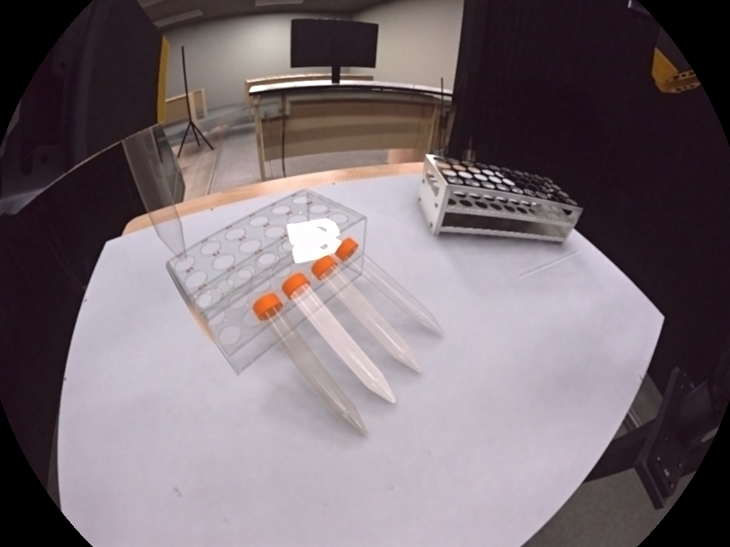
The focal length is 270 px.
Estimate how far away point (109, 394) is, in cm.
14.1
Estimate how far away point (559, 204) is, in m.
0.298
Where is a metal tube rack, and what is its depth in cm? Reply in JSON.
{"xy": [490, 217], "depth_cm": 35.6}
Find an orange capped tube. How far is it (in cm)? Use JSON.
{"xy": [381, 386], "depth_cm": 17.6}
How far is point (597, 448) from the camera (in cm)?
13.3
